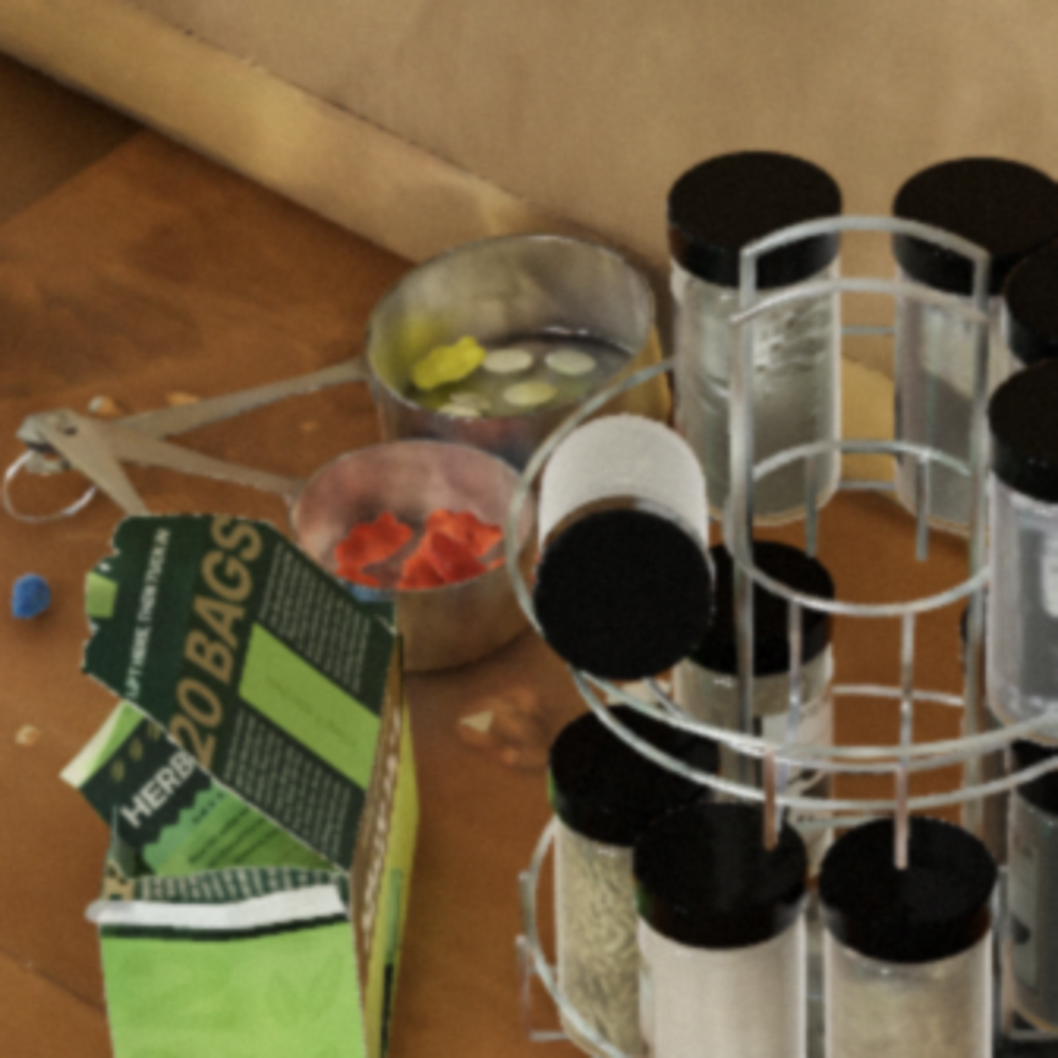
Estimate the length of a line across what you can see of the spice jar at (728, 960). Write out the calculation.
True span ≈ 4.2 cm
Endpoints: (639, 960), (805, 960)
Span in pixels = 805 - 639 = 166 px
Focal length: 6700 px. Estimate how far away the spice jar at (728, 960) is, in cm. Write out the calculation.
Distance from the camera = focal length * true span / span in pixels = 6700 * 4.2 / 166 = 169.5 cm
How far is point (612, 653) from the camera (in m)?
1.66
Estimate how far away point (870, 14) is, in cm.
188.7
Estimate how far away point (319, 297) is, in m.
2.08
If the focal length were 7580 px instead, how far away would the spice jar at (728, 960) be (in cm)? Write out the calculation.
Distance from the camera = focal length * true span / span in pixels = 7580 * 4.2 / 166 = 191.8 cm
